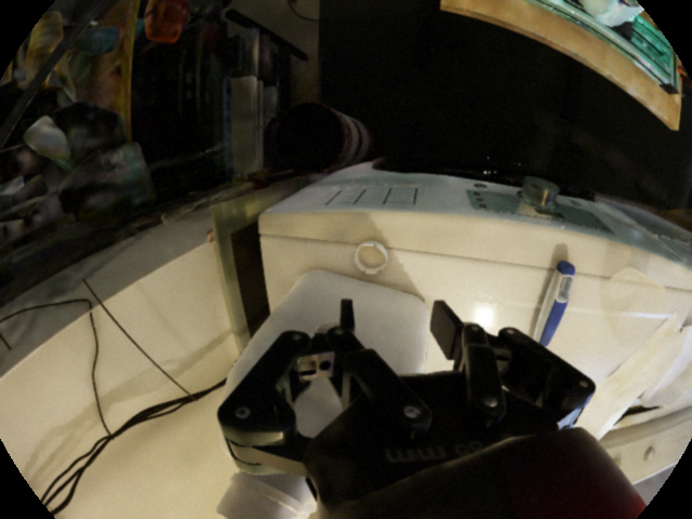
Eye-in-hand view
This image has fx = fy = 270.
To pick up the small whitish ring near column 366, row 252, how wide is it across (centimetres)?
Something like 3.5 cm.

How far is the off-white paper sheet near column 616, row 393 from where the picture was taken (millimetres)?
Estimated at 244 mm.

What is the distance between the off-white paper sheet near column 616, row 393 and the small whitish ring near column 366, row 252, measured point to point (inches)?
Looks like 19.5 in.

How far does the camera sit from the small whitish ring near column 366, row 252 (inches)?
Somewhere near 11.1 in.

